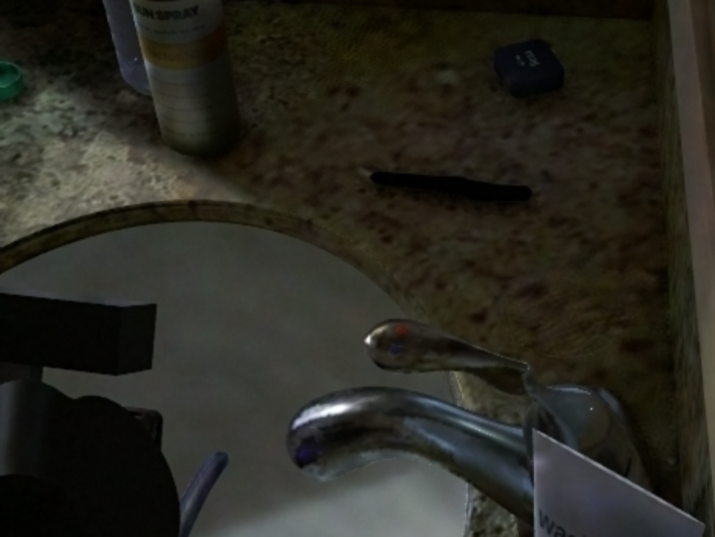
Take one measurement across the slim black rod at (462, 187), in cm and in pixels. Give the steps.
Real span ≈ 10.2 cm
Opposite edges: (369, 175), (530, 197)
Span in the image = √((530 − 369)² + (197 − 175)²) = 162 px
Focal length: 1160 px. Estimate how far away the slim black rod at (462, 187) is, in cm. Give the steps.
Depth = focal length × real span / span in the image = 1160 × 10.2 / 162 = 73.0 cm
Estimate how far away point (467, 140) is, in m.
0.767
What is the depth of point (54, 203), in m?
0.717
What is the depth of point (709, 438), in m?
0.492
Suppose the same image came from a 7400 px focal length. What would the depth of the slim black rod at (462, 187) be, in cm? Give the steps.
Depth = focal length × real span / span in the image = 7400 × 10.2 / 162 = 465.9 cm
